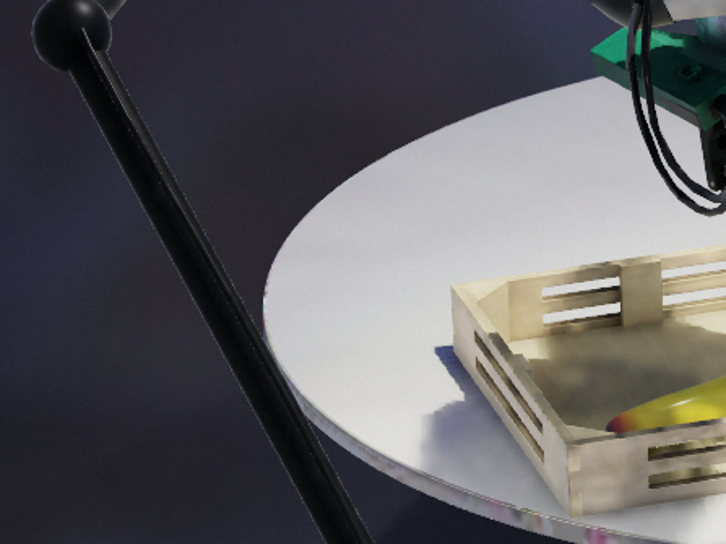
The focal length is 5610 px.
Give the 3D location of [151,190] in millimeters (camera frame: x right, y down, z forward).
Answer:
(-114, -44, 3027)

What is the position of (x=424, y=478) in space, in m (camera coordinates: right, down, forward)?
(0.042, 0.140, 3.804)

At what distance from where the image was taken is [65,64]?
3.050 metres

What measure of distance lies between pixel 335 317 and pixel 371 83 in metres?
0.710

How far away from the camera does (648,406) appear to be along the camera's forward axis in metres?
3.798

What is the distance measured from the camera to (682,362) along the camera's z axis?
3941 mm

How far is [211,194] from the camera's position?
479.5 cm

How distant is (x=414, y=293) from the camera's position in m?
4.102

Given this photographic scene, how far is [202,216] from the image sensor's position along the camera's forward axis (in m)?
4.803

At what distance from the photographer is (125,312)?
4840 millimetres

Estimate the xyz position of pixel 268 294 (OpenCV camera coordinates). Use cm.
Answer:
(-6.9, 1.7, 411.4)

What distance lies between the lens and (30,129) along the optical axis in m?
4.779

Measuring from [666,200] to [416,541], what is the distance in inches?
29.51

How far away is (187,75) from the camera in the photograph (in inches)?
187.20

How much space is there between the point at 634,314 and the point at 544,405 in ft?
0.828
